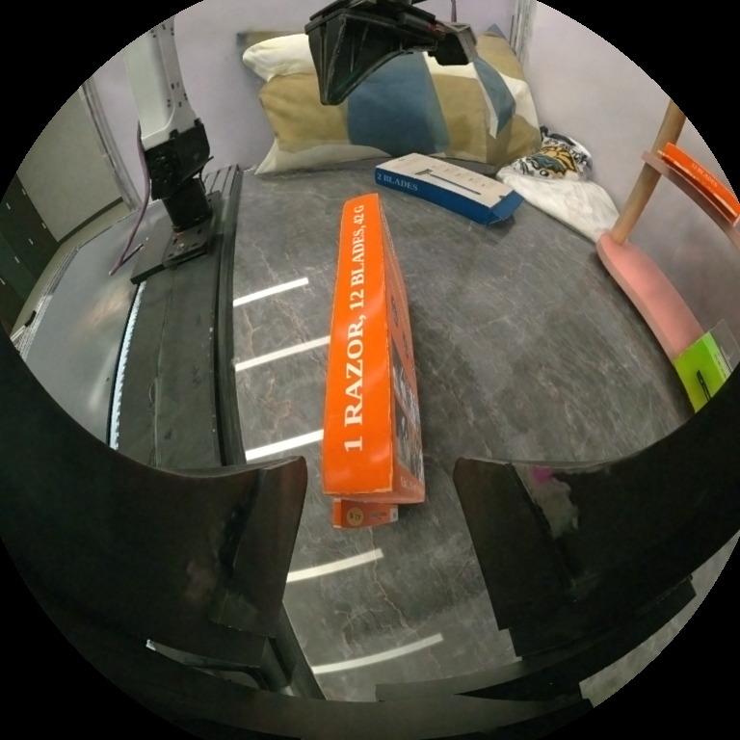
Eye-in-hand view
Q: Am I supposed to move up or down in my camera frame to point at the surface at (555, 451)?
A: down
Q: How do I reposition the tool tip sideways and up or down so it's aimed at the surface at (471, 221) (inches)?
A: right 5.2, then up 3.9
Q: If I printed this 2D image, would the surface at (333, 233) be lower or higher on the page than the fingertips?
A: Higher.
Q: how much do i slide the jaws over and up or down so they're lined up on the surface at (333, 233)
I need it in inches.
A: left 1.9, then up 3.0
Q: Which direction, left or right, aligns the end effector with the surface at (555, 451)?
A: right
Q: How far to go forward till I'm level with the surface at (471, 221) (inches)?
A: 12.1
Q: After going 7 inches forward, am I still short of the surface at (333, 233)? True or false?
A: True.
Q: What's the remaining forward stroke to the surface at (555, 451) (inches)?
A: 2.1
